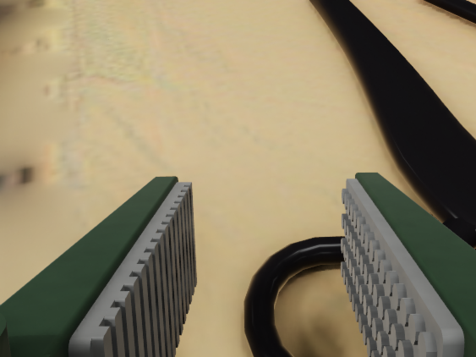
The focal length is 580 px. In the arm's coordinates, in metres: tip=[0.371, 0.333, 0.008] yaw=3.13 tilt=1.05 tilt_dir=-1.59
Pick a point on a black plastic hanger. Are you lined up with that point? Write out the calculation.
Black plastic hanger: at (461, 162)
Spot straight below the gripper: (269, 318)
Error right in the image ~ 0.059 m
Error up in the image ~ 0.054 m
Image right, in the arm's axes = (cos(yaw), sin(yaw)) = (cos(3.13), sin(3.13)) = (-1.000, 0.012)
Image up, in the arm's axes = (-sin(yaw), cos(yaw)) = (-0.012, -1.000)
Move = error right * image right + error up * image up = 0.059 * (-1.000, 0.012) + 0.054 * (-0.012, -1.000) = (-0.060, -0.053) m
New position = tip + move = (0.371, 0.333) + (-0.060, -0.053) = (0.311, 0.280) m
Distance to move = sqrt((-0.060)**2 + (-0.053)**2) = 0.080 m
Lined up (within 0.02 m)? 0.080 >= 0.02, so no
